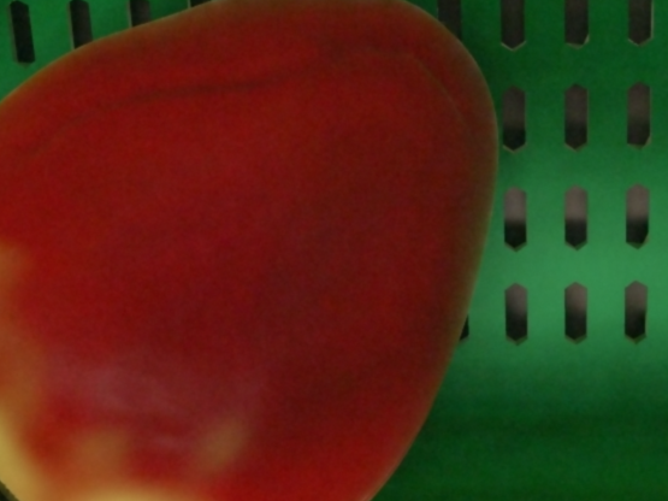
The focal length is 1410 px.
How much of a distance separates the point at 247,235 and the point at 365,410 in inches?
0.79

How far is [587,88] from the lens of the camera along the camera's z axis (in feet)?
0.52

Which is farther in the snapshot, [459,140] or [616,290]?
[616,290]

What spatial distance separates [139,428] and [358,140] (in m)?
0.03

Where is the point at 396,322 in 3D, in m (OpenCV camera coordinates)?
(0.006, 0.006, 0.125)

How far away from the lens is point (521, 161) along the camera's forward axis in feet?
0.53

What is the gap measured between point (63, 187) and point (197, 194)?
0.01 meters

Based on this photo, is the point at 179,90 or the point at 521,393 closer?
the point at 179,90

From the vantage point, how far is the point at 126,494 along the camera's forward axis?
0.12 m

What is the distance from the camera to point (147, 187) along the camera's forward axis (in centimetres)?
11.9

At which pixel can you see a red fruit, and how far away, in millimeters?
(226,223), 119 millimeters

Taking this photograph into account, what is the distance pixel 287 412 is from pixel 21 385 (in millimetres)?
23

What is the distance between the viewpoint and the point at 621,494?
16.6 centimetres

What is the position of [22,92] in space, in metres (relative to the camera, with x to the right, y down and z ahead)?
(-0.029, -0.015, 0.131)

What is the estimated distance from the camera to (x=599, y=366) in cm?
16.8

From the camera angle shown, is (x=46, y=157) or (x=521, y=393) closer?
(x=46, y=157)

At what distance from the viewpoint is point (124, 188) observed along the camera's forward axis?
11.9 centimetres

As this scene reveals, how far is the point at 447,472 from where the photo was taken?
0.559 ft
